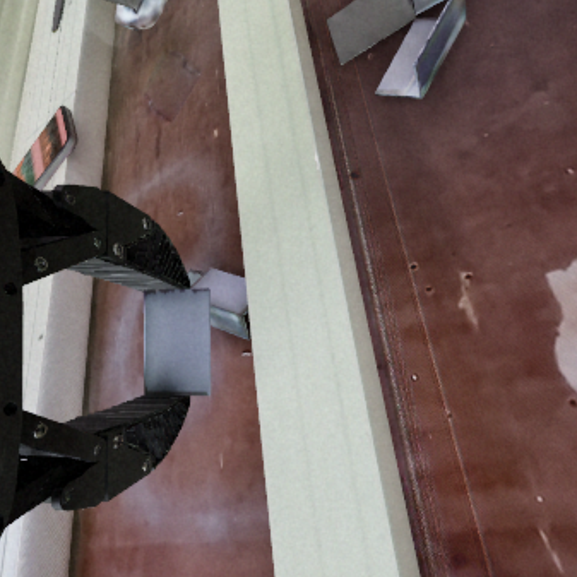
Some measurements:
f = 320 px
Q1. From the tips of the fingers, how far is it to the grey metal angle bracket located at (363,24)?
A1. 10.6 inches

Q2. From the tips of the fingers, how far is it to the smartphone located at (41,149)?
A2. 15.0 inches

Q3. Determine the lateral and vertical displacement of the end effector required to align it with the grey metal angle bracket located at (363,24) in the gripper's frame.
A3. right 4.6 inches, then up 9.2 inches

